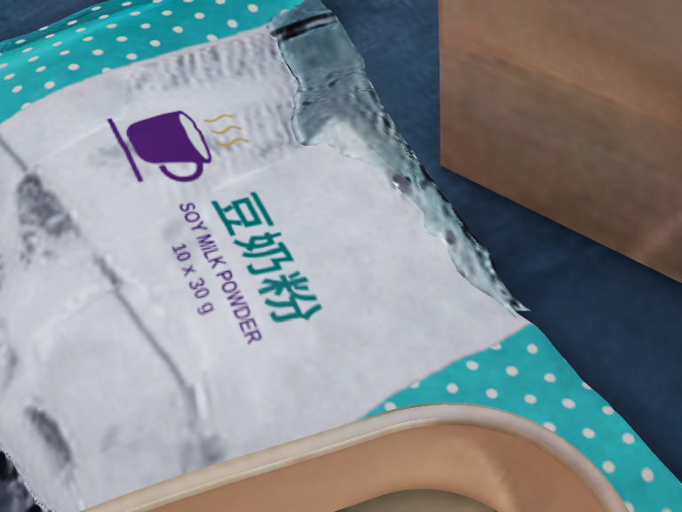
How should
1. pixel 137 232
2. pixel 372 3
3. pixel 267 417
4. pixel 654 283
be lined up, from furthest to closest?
pixel 372 3, pixel 654 283, pixel 137 232, pixel 267 417

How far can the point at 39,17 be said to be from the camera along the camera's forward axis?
1.575 ft

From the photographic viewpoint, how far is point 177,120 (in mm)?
404

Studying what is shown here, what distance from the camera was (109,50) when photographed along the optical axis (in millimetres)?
423

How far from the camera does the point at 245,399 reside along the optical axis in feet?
1.168

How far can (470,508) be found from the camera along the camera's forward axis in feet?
1.082

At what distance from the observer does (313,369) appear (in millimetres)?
362

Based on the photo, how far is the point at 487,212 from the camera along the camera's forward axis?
1.409 ft

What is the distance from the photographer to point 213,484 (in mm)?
289

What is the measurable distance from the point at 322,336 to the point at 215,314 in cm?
2.6

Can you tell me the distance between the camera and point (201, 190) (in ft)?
1.280

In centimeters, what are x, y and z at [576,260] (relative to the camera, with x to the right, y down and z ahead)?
(6.3, 0.1, 41.9)

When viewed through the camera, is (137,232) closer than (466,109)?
Yes

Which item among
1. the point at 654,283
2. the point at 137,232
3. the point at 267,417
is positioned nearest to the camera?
the point at 267,417

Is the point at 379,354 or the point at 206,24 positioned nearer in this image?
the point at 379,354

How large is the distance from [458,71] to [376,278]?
64mm

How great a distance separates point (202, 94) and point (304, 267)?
0.215 feet

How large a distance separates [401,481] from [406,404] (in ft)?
0.124

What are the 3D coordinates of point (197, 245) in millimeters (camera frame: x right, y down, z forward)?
(-35, -2, 379)

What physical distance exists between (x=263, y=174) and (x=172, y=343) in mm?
57

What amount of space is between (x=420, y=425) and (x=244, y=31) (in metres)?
0.179

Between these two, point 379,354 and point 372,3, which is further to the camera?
point 372,3

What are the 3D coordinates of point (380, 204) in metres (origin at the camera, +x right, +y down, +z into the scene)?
(0.010, -0.013, 0.396)
